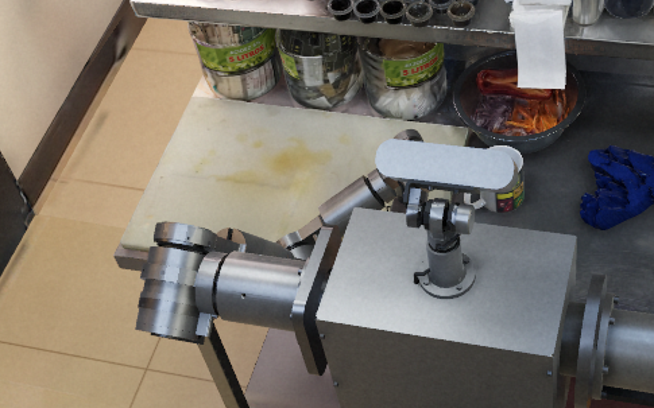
Input: From where the camera stands, is the blue cloth at (x=618, y=182) or the point at (x=558, y=366) closer?
Output: The point at (x=558, y=366) is closest.
Input: Please compute the straight-line distance between the point at (x=248, y=186) and the blue cloth at (x=618, y=182). Report lengths in m.
Output: 0.70m or so.
Input: Say which is nearer to the lens: the point at (x=248, y=186) or the point at (x=380, y=167).
Output: The point at (x=380, y=167), I think.
Input: between the point at (x=343, y=276) and the point at (x=279, y=140) which is further from camera
Output: It would be the point at (x=279, y=140).
Input: Depth of the point at (x=641, y=204) from the viewer in m?
Output: Looks like 2.00m.
Input: Depth of the point at (x=571, y=193) from the viewer in m?
Output: The camera is 2.07m from the point at (x=571, y=193).
